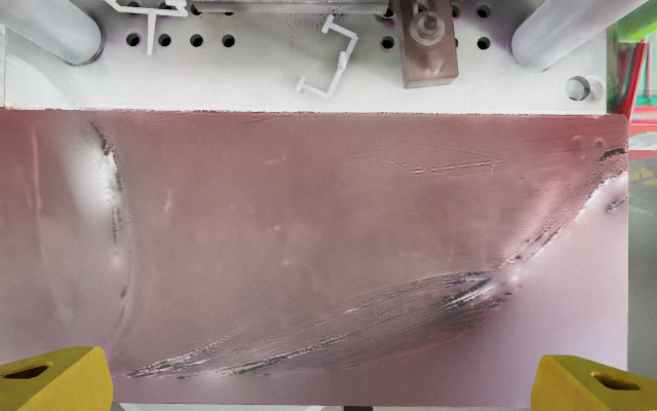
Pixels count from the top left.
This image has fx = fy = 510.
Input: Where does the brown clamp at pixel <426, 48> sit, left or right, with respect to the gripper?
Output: Right
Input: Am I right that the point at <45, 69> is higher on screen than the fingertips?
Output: Yes
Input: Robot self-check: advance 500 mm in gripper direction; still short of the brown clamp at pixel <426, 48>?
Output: No
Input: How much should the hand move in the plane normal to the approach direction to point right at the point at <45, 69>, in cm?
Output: 22.4 cm to the left / 2.8 cm down
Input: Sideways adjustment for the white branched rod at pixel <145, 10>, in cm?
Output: 14.3 cm to the left
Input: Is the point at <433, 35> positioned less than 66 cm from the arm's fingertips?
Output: Yes
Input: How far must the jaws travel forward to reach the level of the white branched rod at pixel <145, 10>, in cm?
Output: 35.3 cm
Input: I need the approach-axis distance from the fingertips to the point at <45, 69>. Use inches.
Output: 13.2 in
